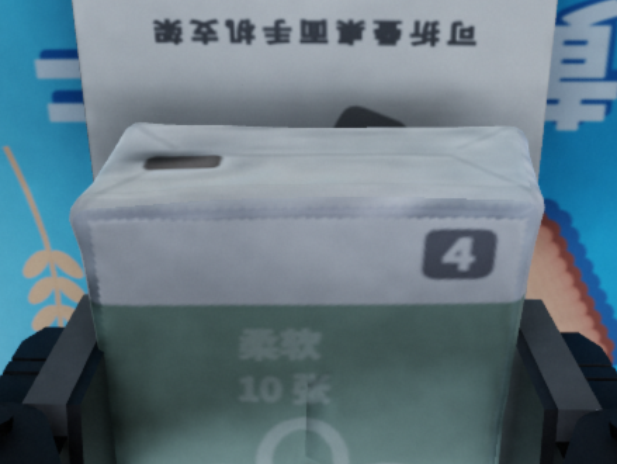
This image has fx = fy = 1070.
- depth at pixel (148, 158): 132 mm
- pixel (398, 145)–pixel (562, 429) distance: 40 mm
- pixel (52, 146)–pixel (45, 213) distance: 14 mm
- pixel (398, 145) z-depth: 134 mm
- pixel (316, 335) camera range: 131 mm
